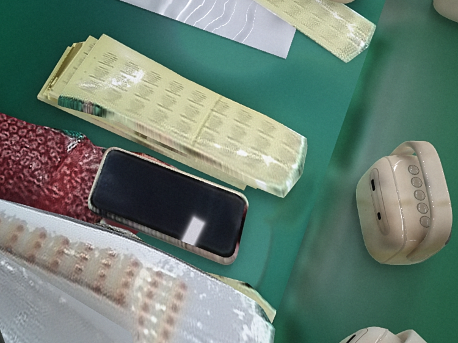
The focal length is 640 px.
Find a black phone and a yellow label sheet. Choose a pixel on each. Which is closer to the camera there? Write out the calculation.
Black phone: at (181, 213), depth ~ 68.0 cm
Yellow label sheet: at (352, 33), depth ~ 82.7 cm
Depths: 68.0 < 82.7
Closer: black phone
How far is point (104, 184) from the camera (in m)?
0.69
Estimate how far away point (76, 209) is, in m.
0.68
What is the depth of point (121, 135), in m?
0.73
